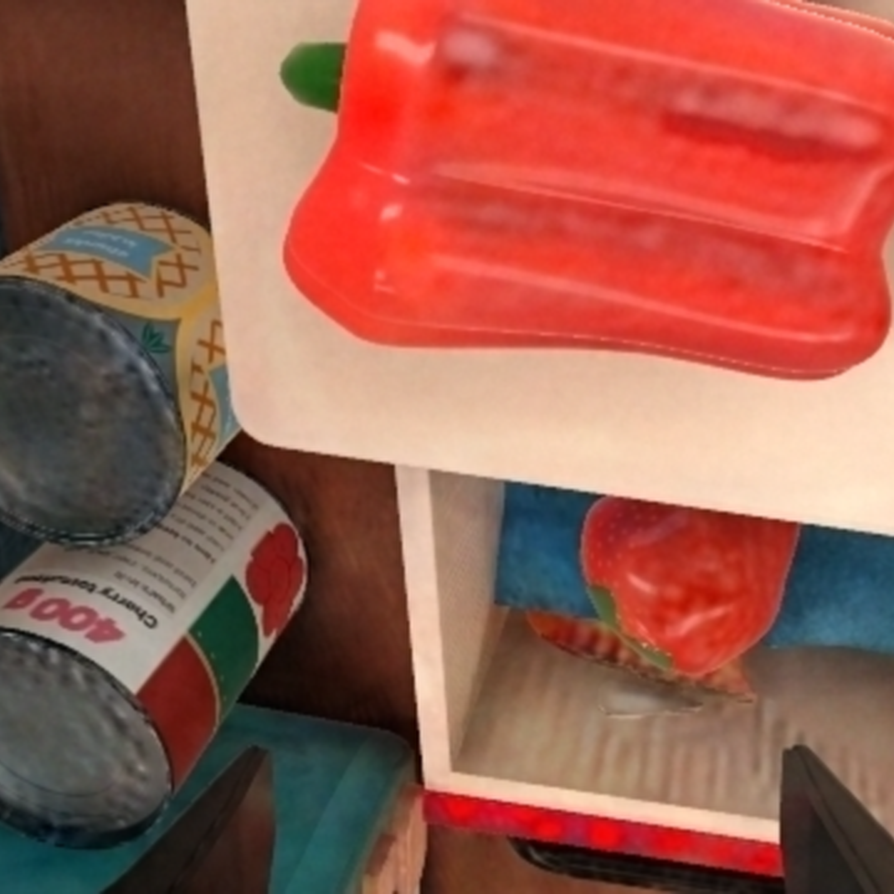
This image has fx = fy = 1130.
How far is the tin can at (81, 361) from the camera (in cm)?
24.0
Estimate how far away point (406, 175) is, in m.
0.102
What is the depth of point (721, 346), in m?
0.110
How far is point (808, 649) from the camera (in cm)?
25.7
